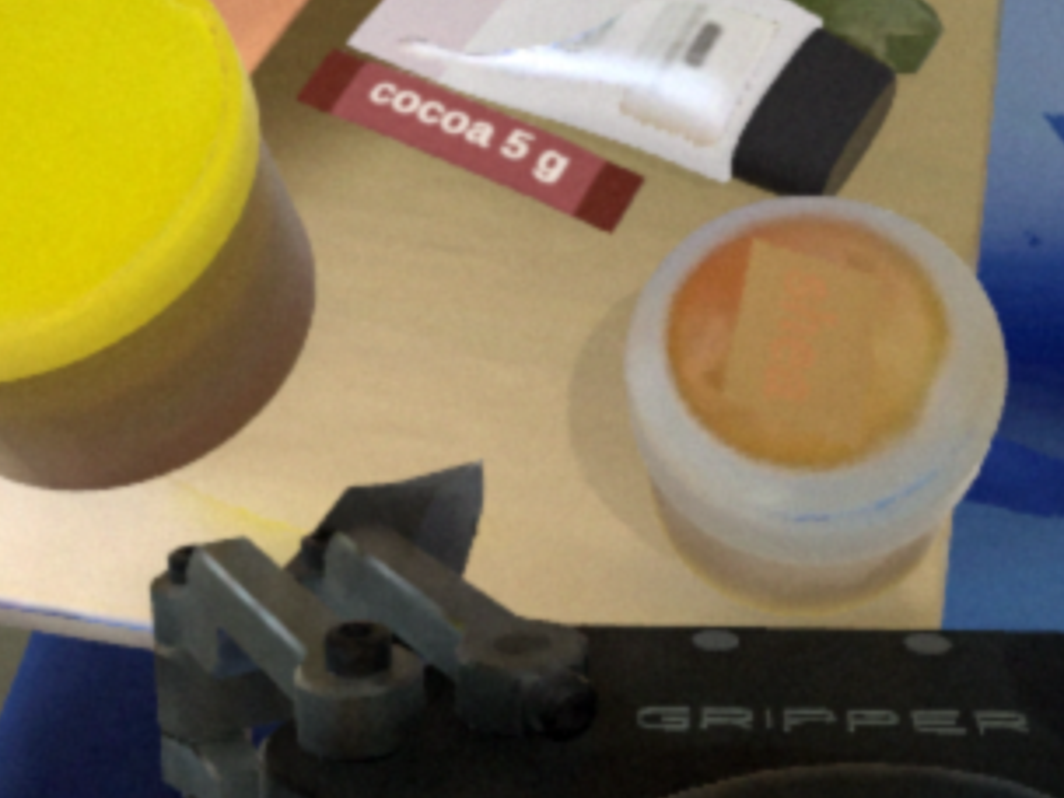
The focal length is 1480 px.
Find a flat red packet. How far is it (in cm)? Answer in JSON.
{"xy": [498, 155], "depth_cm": 34.7}
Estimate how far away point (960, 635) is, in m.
0.143
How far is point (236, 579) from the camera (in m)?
0.137
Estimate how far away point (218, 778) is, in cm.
14.8
